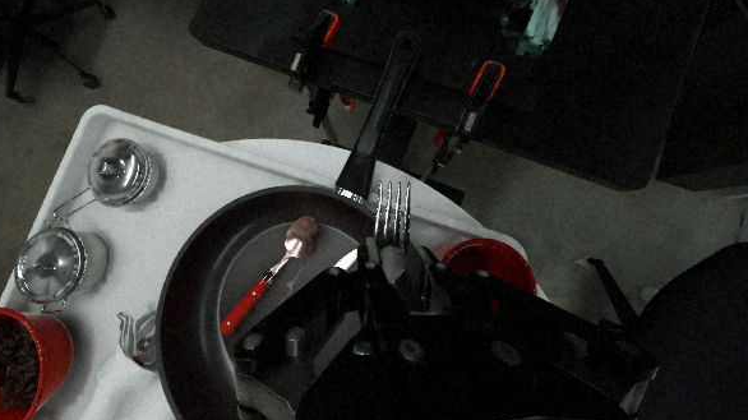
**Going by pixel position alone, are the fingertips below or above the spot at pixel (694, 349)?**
Above.

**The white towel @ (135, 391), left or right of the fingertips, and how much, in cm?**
28.6 cm left.

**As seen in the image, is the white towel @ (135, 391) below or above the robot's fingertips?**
Below.

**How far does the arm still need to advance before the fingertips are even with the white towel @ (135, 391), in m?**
0.078 m.

